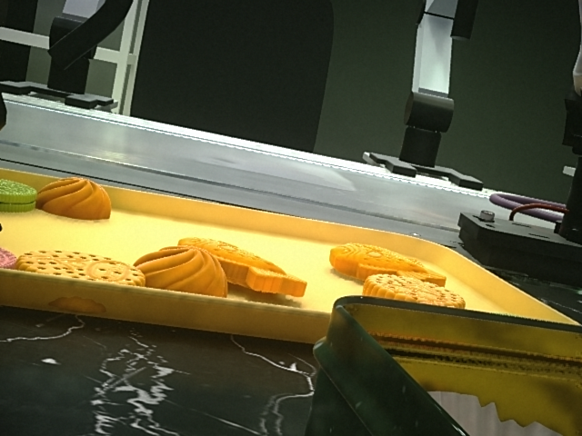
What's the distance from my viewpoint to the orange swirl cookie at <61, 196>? 47.7 centimetres
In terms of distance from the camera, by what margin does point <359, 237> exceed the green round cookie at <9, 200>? 10.9 centimetres
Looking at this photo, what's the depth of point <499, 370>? 21.5 centimetres
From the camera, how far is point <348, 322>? 17.9 centimetres
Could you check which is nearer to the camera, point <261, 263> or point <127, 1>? Point <261, 263>
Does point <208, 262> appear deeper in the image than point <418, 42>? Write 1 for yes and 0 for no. 0
